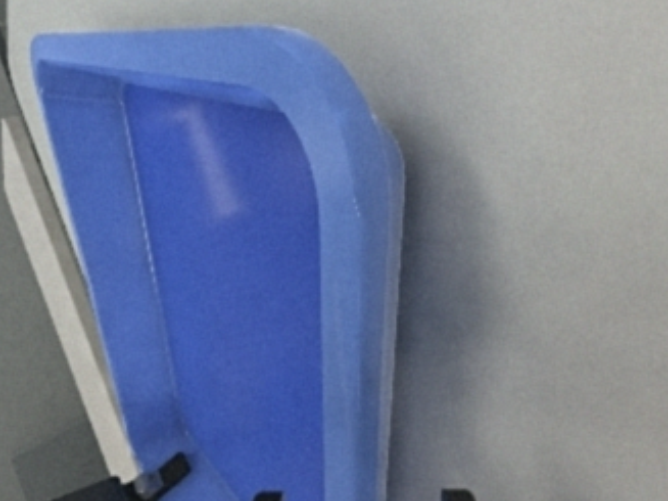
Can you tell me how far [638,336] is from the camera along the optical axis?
9.4 cm

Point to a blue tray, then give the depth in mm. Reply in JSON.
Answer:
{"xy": [229, 281], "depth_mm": 243}

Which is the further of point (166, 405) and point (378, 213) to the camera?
point (166, 405)

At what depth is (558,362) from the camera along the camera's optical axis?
0.111 metres

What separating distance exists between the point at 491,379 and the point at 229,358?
18.9 centimetres

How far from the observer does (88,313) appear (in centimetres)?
79.8

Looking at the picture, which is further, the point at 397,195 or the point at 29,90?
the point at 29,90

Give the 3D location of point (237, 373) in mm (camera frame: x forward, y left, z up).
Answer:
(276, 59, -75)

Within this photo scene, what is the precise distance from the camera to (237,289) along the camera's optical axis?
0.238 metres

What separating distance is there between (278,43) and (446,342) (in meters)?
0.103

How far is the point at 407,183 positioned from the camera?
0.129m

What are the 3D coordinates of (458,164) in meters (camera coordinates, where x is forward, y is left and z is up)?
(0.114, -0.035, 0.024)

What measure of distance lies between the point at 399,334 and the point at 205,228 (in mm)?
140

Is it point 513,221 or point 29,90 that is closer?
point 513,221

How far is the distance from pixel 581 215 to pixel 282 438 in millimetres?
214

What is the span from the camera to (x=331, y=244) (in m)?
0.092

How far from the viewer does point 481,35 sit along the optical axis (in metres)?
0.097

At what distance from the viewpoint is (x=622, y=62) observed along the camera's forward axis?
3.09 inches
